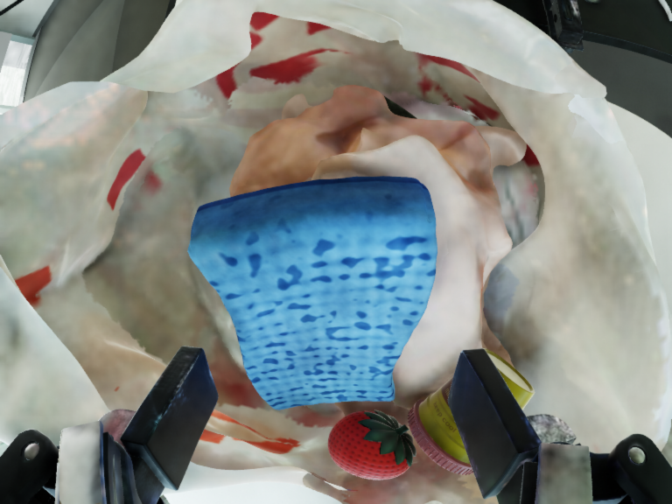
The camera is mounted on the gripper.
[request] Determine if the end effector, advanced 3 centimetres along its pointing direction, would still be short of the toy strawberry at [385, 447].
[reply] no
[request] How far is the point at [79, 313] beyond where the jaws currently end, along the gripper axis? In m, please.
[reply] 0.052 metres
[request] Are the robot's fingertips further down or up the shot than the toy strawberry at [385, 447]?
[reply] up
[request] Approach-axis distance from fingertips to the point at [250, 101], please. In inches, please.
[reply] 5.1 inches
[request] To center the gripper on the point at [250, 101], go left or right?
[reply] left
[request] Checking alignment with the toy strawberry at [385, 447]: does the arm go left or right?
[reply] right
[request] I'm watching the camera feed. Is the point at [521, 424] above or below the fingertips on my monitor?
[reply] below
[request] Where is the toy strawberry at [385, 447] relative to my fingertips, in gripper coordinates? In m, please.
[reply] right by 0.025 metres, down by 0.066 metres, forward by 0.013 metres
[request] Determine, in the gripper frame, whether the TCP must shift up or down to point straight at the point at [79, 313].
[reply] down
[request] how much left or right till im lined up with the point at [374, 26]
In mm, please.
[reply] right by 12 millimetres
